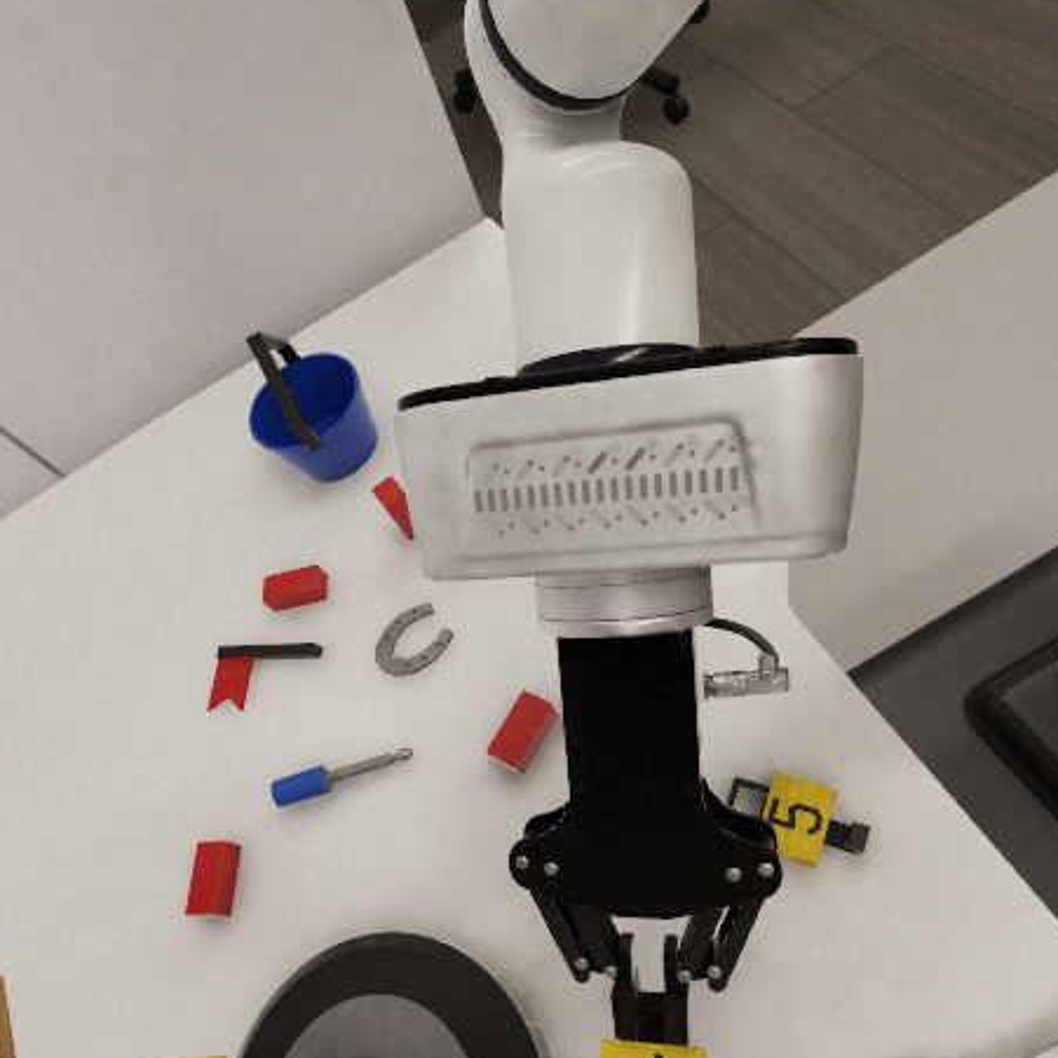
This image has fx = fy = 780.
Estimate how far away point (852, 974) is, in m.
0.339
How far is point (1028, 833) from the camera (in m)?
0.712
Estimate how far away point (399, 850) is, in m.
0.427
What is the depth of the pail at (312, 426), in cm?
55.1
